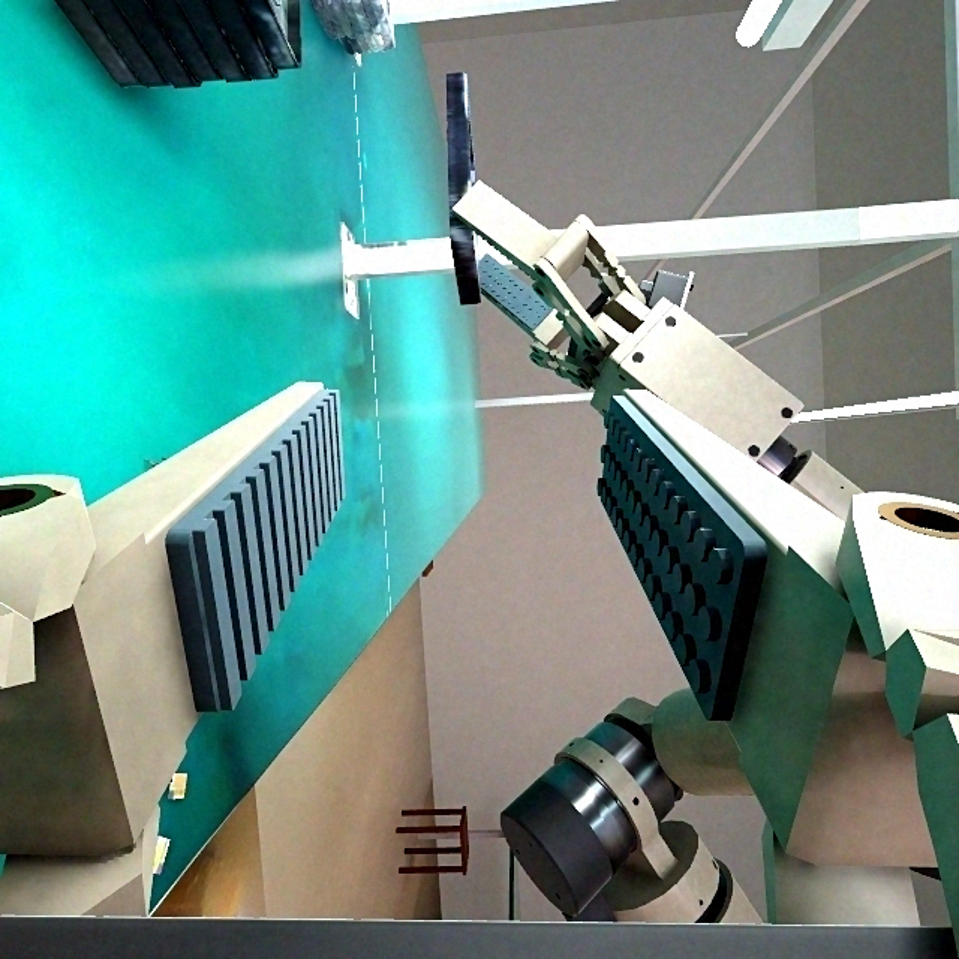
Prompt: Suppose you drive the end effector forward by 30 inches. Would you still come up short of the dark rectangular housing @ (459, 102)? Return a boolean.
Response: False

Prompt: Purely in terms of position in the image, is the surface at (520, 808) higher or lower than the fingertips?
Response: Lower

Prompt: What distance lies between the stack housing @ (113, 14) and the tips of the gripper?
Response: Roughly 11.2 inches

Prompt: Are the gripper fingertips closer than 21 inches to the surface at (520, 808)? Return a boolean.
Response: True

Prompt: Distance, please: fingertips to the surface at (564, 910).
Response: Roughly 16.9 inches

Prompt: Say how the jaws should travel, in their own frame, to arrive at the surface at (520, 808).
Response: Right: 1.2 inches; down: 13.0 inches; forward: 8.1 inches

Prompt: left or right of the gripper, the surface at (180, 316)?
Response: Left

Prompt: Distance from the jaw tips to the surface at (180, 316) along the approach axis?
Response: Roughly 9.5 inches

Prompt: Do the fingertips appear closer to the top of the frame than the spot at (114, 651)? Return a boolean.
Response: True

